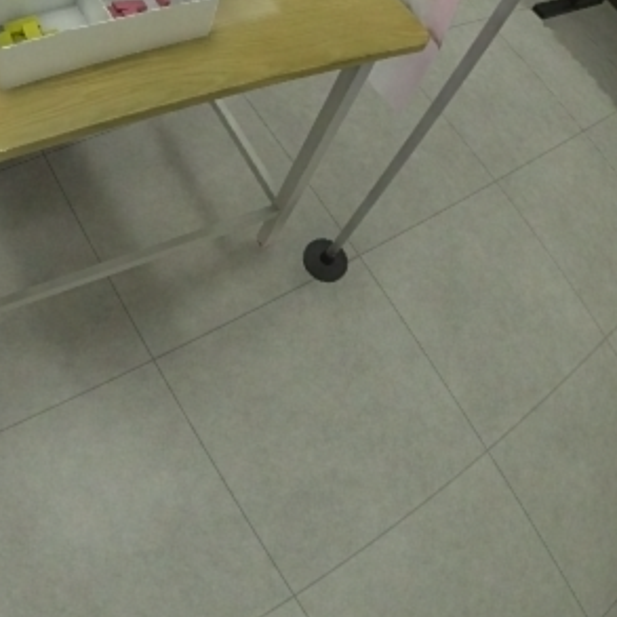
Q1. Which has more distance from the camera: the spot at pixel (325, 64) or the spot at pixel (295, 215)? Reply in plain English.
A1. That would be the spot at pixel (295, 215).

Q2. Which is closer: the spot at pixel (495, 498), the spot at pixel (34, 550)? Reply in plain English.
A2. The spot at pixel (34, 550) is closer.

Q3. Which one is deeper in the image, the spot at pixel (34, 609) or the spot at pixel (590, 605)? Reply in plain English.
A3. The spot at pixel (590, 605) is the farther one.

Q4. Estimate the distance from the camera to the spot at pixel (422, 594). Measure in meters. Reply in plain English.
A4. Maybe 1.34 m.

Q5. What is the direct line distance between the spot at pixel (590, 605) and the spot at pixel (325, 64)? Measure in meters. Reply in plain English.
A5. About 1.49 m, straight-line.

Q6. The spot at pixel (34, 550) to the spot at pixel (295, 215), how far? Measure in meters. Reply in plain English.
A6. Roughly 1.02 m in a straight line.

